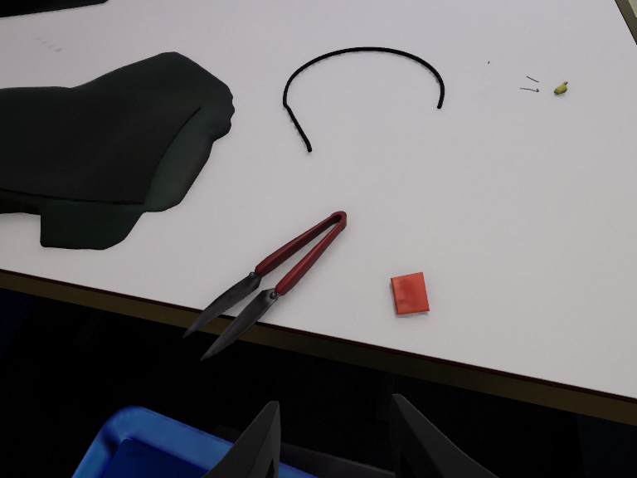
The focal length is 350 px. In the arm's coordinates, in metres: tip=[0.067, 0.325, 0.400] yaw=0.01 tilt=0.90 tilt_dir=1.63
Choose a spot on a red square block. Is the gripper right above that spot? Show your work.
Red square block: pixel (407, 289)
Where the gripper would land: (349, 462)
Offset right in the picture ≈ 0.038 m
Offset up in the picture ≈ 0.066 m
Picture right, in the arm's axes = (cos(yaw), sin(yaw)) = (cos(0.01), sin(0.01)) = (1.000, 0.010)
Picture up, in the arm's axes = (-sin(yaw), cos(yaw)) = (-0.010, 1.000)
Move = offset right × picture right + offset up × picture up = 0.038 × (1.000, 0.010) + 0.066 × (-0.010, 1.000) = (0.037, 0.066) m
Target = tip + move = (0.067, 0.325) + (0.037, 0.066) = (0.104, 0.391) m
Length of the move = √(0.037² + 0.066²) = 0.076 m
Lined up (within 0.02 m)? 0.076 ≥ 0.02, so no
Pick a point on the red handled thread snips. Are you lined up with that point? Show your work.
Red handled thread snips: pixel (299, 270)
Where the gripper would land: (349, 462)
Offset right in the picture ≈ -0.018 m
Offset up in the picture ≈ 0.077 m
Picture right, in the arm's axes = (cos(yaw), sin(yaw)) = (cos(0.01), sin(0.01)) = (1.000, 0.010)
Picture up, in the arm's axes = (-sin(yaw), cos(yaw)) = (-0.010, 1.000)
Move = offset right × picture right + offset up × picture up = -0.018 × (1.000, 0.010) + 0.077 × (-0.010, 1.000) = (-0.019, 0.077) m
Target = tip + move = (0.067, 0.325) + (-0.019, 0.077) = (0.048, 0.402) m
Length of the move = √((-0.019)² + 0.077²) = 0.079 m
Lined up (within 0.02 m)? 0.079 ≥ 0.02, so no
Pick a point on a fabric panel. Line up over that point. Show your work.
Fabric panel: pixel (47, 162)
Where the gripper would land: (349, 462)
Offset right in the picture ≈ -0.212 m
Offset up in the picture ≈ 0.182 m
Picture right, in the arm's axes = (cos(yaw), sin(yaw)) = (cos(0.01), sin(0.01)) = (1.000, 0.010)
Picture up, in the arm's axes = (-sin(yaw), cos(yaw)) = (-0.010, 1.000)
Move = offset right × picture right + offset up × picture up = -0.212 × (1.000, 0.010) + 0.182 × (-0.010, 1.000) = (-0.214, 0.180) m
Target = tip + move = (0.067, 0.325) + (-0.214, 0.180) = (-0.147, 0.505) m
Length of the move = √((-0.214)² + 0.180²) = 0.280 m
Already lined up (within 0.02 m)? 0.280 ≥ 0.02, so no
